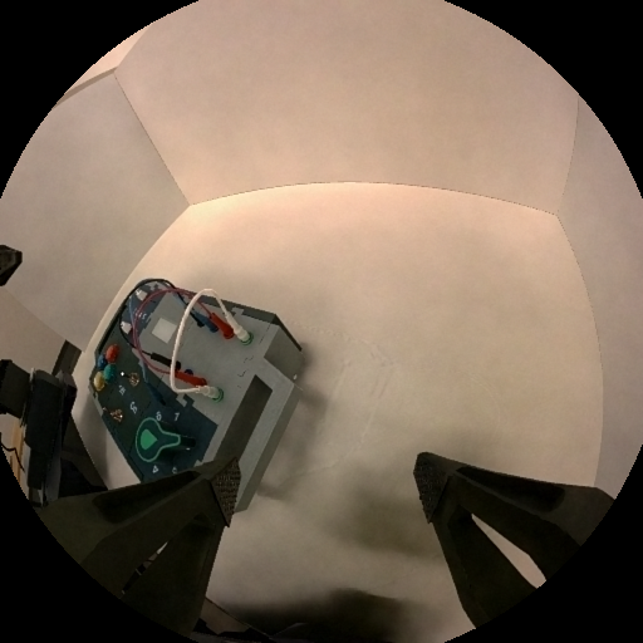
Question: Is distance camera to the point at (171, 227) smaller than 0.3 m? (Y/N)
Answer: N

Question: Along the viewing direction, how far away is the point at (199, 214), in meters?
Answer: 0.611 m

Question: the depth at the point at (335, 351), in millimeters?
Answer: 266 mm

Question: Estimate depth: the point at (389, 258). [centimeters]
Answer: 31.6 cm

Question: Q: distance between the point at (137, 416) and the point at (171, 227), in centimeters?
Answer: 68.0 cm

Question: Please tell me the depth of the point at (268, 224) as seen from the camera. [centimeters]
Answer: 44.6 cm

